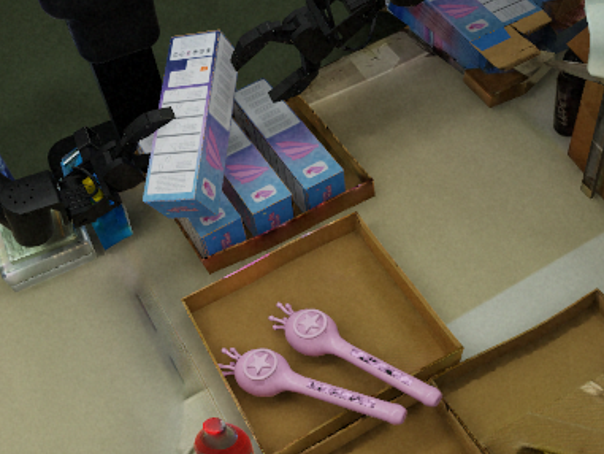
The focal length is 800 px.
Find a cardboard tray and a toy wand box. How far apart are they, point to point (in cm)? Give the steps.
Cardboard tray: pixel (593, 394), depth ≈ 130.0 cm
Toy wand box: pixel (206, 103), depth ≈ 136.8 cm
Gap in the image plane ≈ 79.3 cm
Depth gap = 136.8 - 130.0 = 6.8 cm
Total distance = √(gap in the image plane² + depth gap²) = √(79.3² + 6.8²) = 79.6 cm
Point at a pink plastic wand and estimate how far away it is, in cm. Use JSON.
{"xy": [251, 372], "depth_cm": 132.7}
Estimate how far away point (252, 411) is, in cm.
134.8
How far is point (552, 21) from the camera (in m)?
1.706
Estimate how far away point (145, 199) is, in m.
1.349
